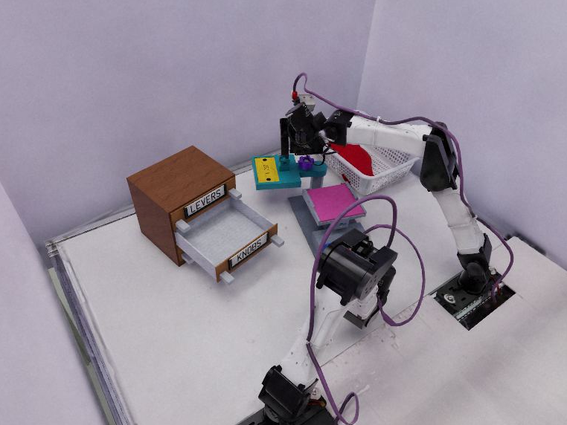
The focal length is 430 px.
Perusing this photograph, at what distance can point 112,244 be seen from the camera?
3.957 feet

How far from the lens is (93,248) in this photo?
3.915ft

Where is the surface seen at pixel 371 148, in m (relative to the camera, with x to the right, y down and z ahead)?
(0.328, -0.236, 1.582)

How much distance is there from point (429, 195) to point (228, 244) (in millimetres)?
718

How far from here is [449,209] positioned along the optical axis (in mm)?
984

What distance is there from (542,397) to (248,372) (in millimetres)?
650

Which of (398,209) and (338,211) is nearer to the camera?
(338,211)

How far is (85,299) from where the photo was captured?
107.2cm

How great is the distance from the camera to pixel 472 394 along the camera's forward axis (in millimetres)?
936

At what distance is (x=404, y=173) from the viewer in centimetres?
144.1

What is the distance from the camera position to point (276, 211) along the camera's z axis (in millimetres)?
1333

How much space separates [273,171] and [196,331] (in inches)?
19.78

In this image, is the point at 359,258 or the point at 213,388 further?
the point at 213,388

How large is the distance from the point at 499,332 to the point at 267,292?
0.585 meters

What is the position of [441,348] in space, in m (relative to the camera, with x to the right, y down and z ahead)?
(0.376, 0.324, 1.012)

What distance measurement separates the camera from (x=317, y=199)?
1.216 meters

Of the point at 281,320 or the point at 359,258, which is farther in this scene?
the point at 281,320

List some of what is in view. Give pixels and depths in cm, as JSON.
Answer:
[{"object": "heat press", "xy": [309, 229], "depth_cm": 126.8}, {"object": "chest", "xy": [163, 217], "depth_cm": 105.2}, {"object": "cover plate", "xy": [268, 163], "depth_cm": 128.1}]
